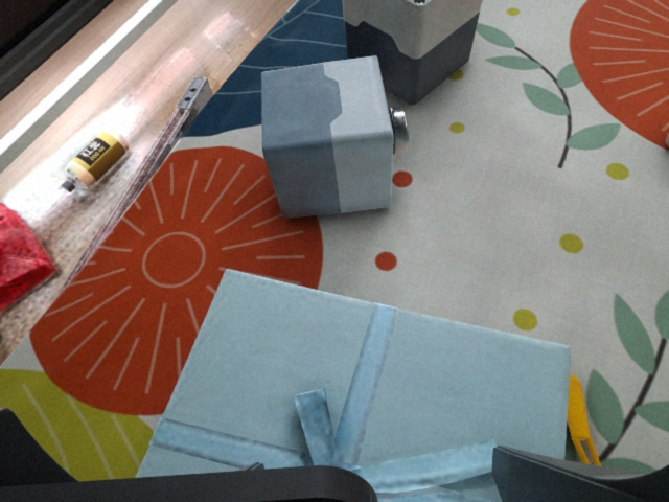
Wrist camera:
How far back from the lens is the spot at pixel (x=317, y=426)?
16.8 cm.
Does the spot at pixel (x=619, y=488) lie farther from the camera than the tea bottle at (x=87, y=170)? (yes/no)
No.
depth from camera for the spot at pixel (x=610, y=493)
8.0 cm.
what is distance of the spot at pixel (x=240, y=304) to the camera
20.5 cm.
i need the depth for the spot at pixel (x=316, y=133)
25.7 cm.
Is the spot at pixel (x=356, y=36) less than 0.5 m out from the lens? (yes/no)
Yes.
